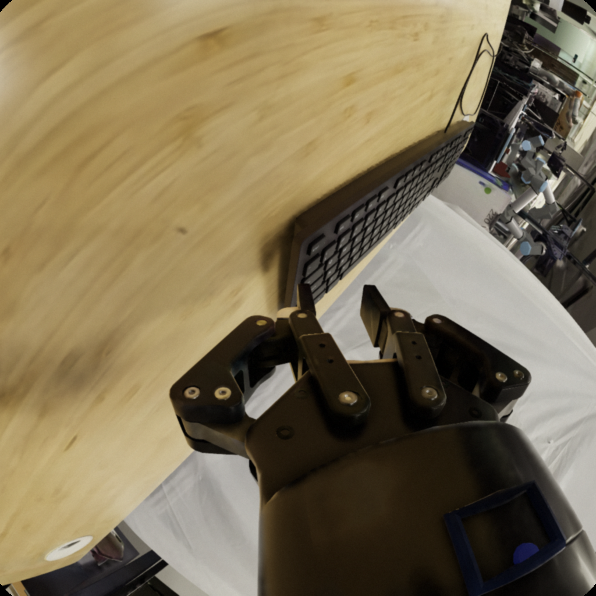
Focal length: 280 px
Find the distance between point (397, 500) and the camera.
1.3 inches
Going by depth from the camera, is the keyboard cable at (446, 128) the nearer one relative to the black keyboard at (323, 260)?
No
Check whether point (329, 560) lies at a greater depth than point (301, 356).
No
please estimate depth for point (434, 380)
3.2 inches
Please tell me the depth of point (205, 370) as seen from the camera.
3.6 inches
